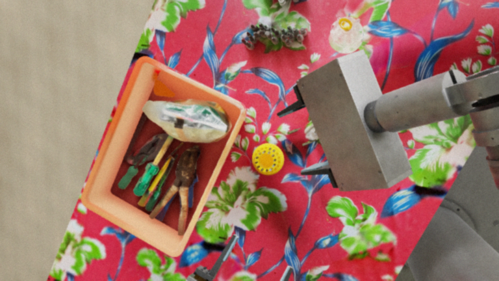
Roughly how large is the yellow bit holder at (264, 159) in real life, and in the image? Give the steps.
Real span ≈ 5.5 cm
Edges: (256, 147), (279, 170)
Apparent span = √((279 - 256)² + (170 - 147)²) = 33 px
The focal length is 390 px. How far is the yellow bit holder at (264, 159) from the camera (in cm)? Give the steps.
Depth = focal length · real span / apparent span = 390 · 5.5 / 33 = 65.0 cm
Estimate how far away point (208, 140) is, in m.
0.66
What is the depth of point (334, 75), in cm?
42.9
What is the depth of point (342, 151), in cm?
46.1
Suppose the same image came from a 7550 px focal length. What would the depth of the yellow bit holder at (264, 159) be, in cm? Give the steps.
Depth = focal length · real span / apparent span = 7550 · 5.5 / 33 = 1258.3 cm
